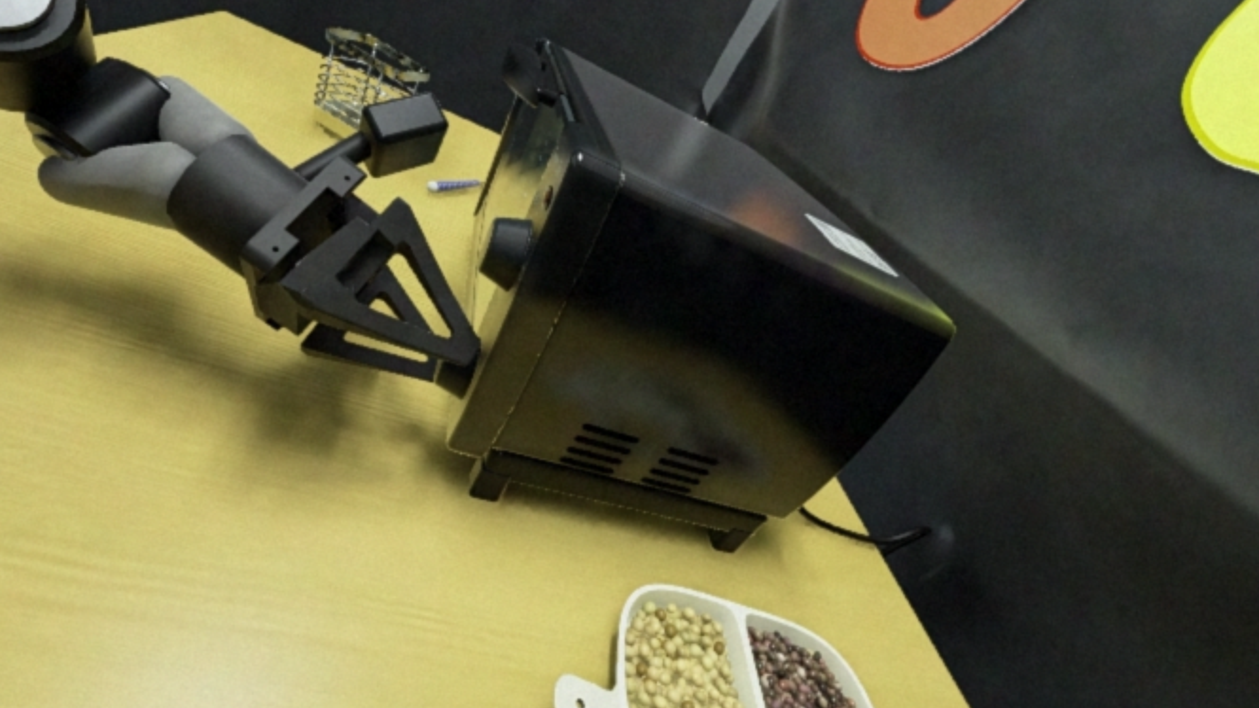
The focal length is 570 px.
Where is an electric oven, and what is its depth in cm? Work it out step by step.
Position in the image: (750, 309)
Edges: (469, 259), (935, 360)
Size in the image = √((935 − 469)² + (360 − 259)²) = 477 px
Actual size ≈ 25.3 cm
Distance = focal length × actual size / size in the image = 570 × 25.3 / 477 = 30.2 cm
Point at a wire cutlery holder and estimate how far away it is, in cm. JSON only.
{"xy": [326, 116], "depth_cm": 64.1}
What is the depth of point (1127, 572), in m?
0.406
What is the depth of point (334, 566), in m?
0.267
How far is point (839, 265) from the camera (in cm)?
28.6
